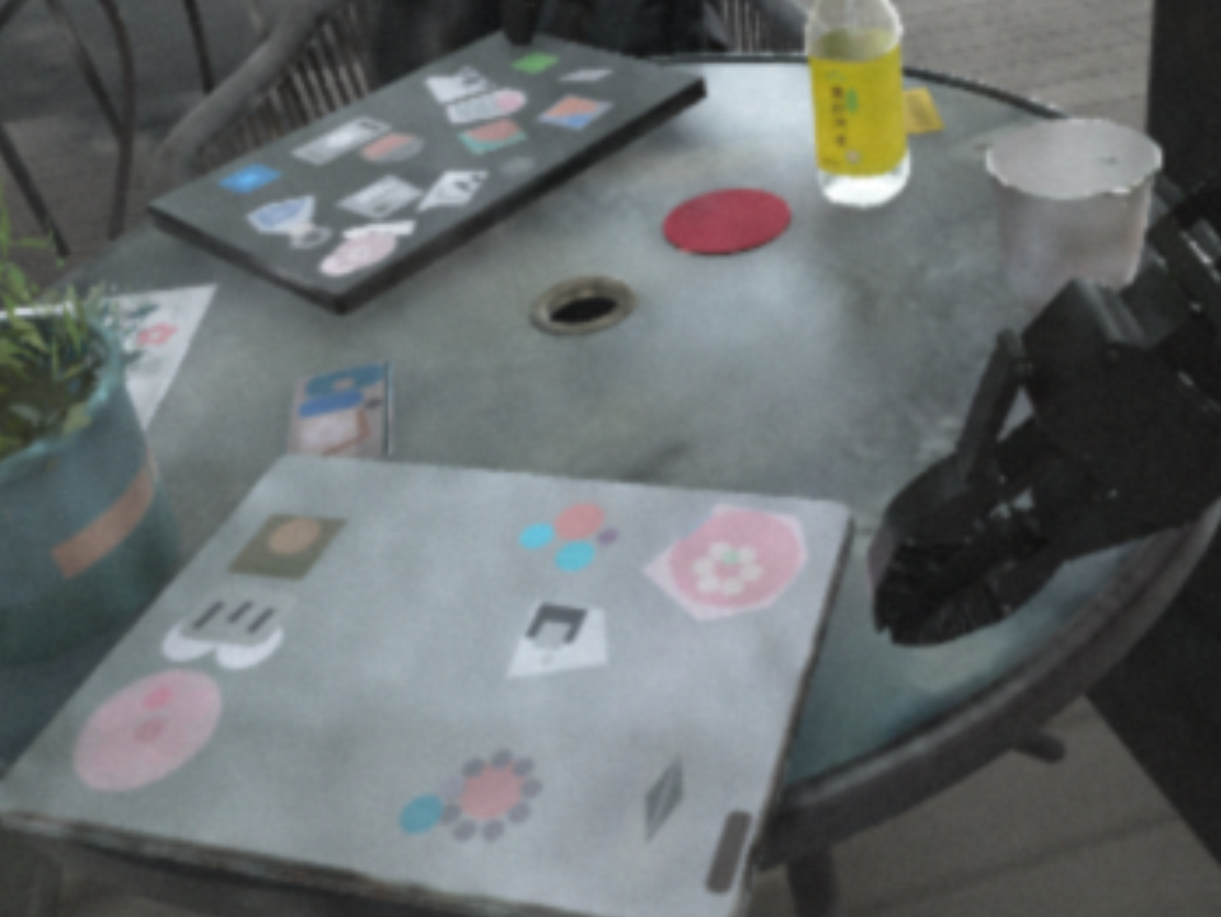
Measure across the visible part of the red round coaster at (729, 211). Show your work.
Actual size ≈ 8.6 cm
Edge pixels: (664, 222), (789, 222)
Size in pixels = 789 - 664 = 125 px
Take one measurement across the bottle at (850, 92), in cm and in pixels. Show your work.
Actual size ≈ 5.8 cm
Edge pixels: (812, 95), (902, 90)
Size in pixels = √((902 - 812)² + (95 - 90)²) = 90 px
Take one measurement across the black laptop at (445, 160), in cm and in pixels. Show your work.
Actual size ≈ 35.3 cm
Edge pixels: (232, 265), (646, 62)
Size in pixels = √((646 - 232)² + (265 - 62)²) = 461 px
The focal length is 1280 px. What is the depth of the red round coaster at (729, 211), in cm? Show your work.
Depth = focal length × actual size / size in pixels = 1280 × 8.6 / 125 = 88.1 cm
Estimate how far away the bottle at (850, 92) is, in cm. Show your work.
Depth = focal length × actual size / size in pixels = 1280 × 5.8 / 90 = 82.5 cm
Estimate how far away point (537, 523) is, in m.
0.596
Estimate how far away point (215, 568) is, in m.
0.593
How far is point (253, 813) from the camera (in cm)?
47.9
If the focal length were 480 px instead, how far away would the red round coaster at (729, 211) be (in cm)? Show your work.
Depth = focal length × actual size / size in pixels = 480 × 8.6 / 125 = 33.0 cm
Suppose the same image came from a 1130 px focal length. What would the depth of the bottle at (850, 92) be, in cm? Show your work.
Depth = focal length × actual size / size in pixels = 1130 × 5.8 / 90 = 72.8 cm
